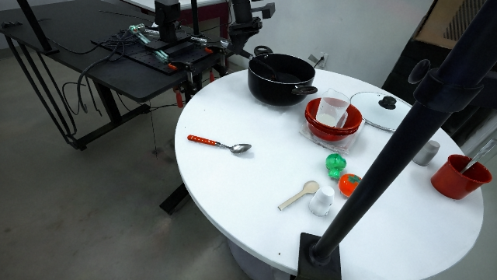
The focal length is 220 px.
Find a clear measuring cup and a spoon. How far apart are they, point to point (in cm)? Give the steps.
Clear measuring cup: pixel (335, 101), depth ≈ 69.9 cm
Spoon: pixel (233, 150), depth ≈ 62.9 cm
Gap across the image ≈ 35.0 cm
Depth gap = 69.9 - 62.9 = 7.0 cm
Distance = √(gap across the image² + depth gap²) = √(35.0² + 7.0²) = 35.7 cm
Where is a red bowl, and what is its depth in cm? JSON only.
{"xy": [335, 137], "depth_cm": 63.7}
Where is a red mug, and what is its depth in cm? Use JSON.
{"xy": [443, 180], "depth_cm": 55.8}
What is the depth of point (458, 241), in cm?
48.1
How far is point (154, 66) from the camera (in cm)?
81.1
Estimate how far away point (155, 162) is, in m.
1.519
